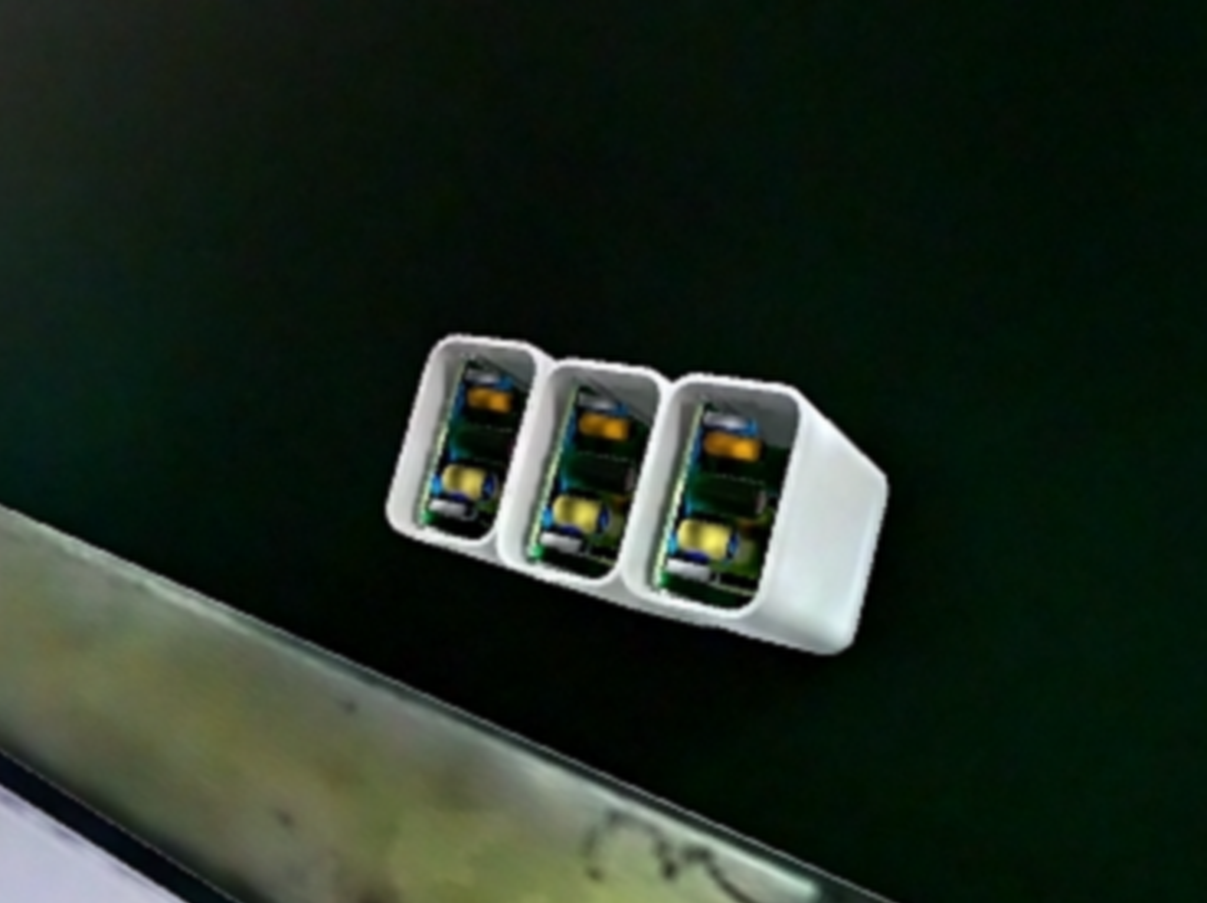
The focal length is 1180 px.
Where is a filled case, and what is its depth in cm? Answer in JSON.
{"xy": [753, 525], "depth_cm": 19.1}
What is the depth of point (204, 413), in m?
0.305
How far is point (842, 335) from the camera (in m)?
0.230
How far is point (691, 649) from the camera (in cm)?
22.8
